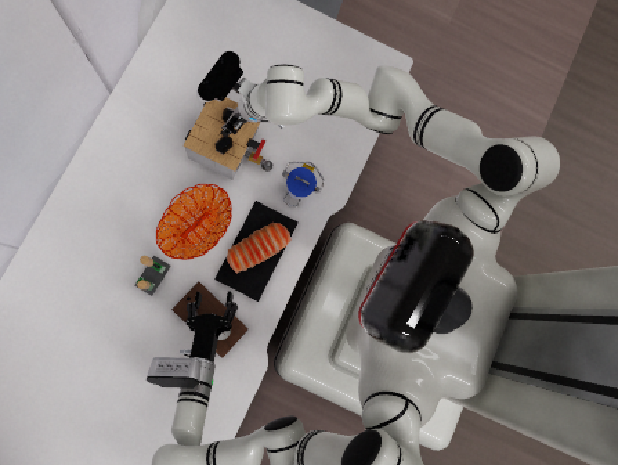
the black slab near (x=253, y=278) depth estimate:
1.39 m
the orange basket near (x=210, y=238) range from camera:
1.37 m
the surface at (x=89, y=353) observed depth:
1.34 m
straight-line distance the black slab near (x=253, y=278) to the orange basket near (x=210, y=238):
0.13 m
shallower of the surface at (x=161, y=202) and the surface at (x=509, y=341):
The surface at (x=509, y=341)
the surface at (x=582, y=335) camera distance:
0.75 m
